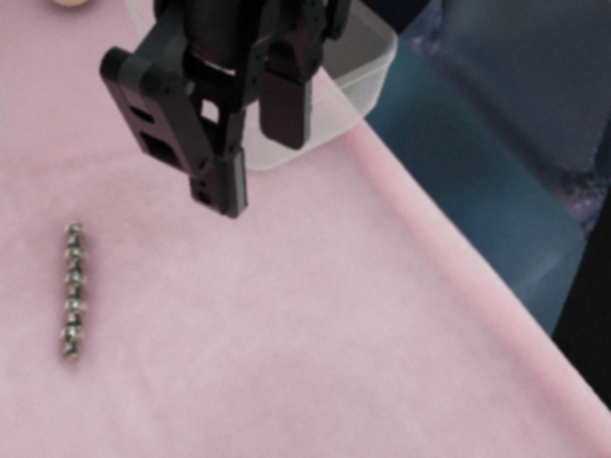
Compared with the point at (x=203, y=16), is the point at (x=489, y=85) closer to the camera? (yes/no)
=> No.
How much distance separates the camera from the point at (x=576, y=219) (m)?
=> That's 0.780 metres.
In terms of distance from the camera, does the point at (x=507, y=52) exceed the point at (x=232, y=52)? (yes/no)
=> Yes.
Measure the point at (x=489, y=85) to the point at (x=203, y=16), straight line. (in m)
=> Best guess: 0.514 metres.
